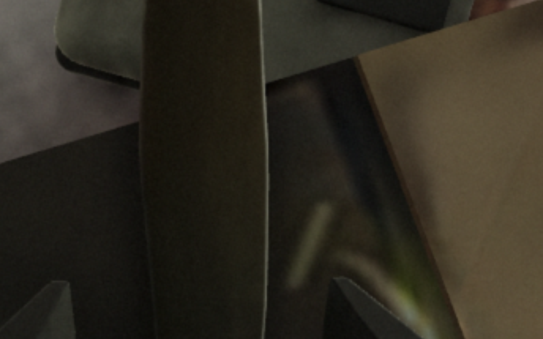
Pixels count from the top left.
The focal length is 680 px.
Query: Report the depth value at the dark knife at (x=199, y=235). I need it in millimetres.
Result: 131 mm
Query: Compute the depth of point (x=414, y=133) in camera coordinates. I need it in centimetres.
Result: 14.3 cm
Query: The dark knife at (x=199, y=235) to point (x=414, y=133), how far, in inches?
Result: 1.9 in
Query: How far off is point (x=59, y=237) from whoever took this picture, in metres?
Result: 0.143 m
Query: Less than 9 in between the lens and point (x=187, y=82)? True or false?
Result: True
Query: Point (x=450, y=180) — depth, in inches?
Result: 5.7 in
